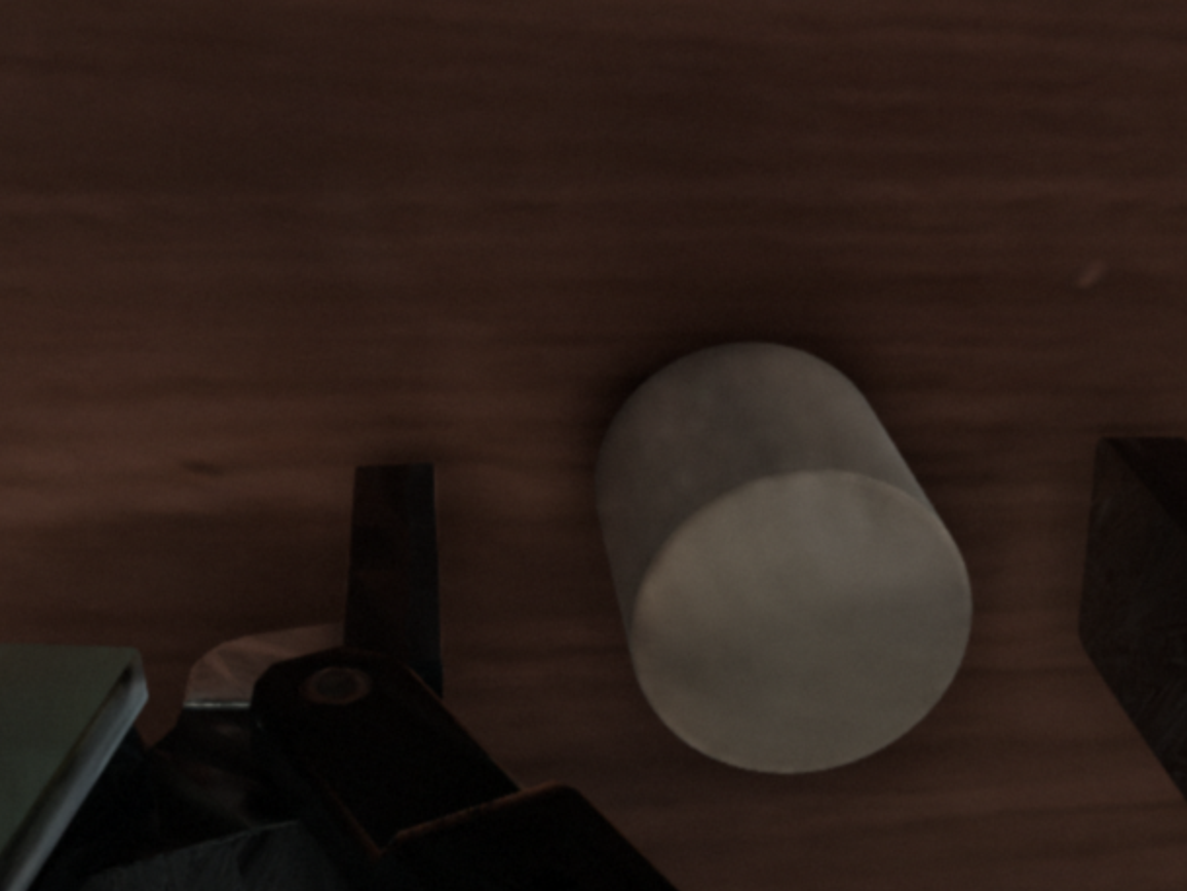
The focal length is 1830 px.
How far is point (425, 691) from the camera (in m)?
0.12
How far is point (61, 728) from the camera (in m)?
0.11
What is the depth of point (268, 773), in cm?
12.0
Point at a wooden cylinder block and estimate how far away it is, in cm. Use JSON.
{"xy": [811, 615], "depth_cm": 15.1}
